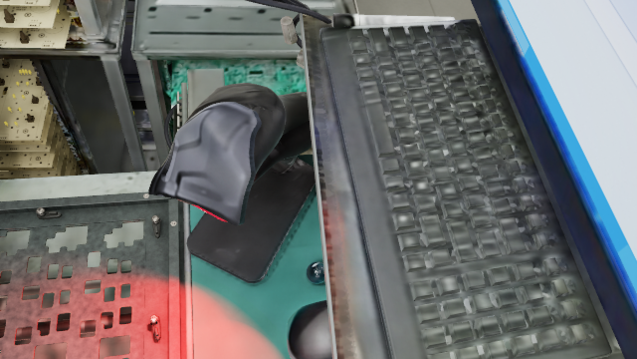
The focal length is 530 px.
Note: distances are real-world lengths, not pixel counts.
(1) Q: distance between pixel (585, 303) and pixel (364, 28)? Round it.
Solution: Somewhere around 28 cm.
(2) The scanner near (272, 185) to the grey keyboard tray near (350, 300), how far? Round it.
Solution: approx 23 cm
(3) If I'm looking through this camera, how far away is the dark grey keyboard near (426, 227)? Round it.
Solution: Roughly 36 cm.
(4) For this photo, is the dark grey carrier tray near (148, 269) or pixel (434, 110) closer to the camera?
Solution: Closer: pixel (434, 110)
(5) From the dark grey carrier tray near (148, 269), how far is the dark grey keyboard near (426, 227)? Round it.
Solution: I get 28 cm.
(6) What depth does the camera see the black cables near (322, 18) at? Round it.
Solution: I'd estimate 47 cm.
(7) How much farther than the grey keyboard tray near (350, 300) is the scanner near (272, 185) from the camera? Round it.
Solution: About 21 cm.
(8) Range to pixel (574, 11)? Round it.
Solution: Around 29 cm.
